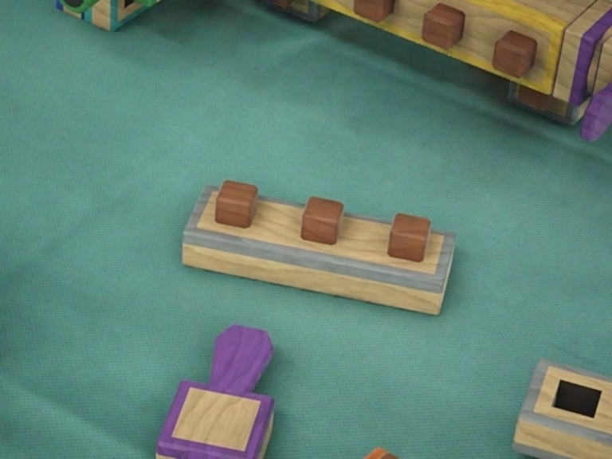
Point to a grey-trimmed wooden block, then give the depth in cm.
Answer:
[272,253], 63.5 cm

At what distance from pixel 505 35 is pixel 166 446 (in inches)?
9.10

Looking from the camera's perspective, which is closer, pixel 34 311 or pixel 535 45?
pixel 34 311

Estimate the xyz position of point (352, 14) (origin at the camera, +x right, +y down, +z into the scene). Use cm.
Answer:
(1.9, -8.9, 73.3)

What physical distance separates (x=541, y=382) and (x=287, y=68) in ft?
0.780

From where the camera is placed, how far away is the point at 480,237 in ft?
2.217

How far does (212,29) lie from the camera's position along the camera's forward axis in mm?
780

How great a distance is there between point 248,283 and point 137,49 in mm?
162

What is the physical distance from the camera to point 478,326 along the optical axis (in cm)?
63.4

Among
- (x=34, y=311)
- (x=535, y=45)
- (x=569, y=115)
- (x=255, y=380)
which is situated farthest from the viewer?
(x=569, y=115)

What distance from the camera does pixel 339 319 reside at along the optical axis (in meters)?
0.631

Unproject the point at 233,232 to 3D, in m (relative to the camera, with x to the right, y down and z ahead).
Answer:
(-0.026, 0.001, 0.640)

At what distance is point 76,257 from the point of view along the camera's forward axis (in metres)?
0.648

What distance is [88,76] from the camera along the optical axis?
2.438 feet

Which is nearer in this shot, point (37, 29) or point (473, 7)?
point (473, 7)

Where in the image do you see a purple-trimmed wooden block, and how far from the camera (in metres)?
[229,409], 0.567 metres

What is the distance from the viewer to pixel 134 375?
1.969 feet

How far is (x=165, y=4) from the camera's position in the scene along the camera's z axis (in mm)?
794

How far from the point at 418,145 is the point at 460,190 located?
3.3 cm
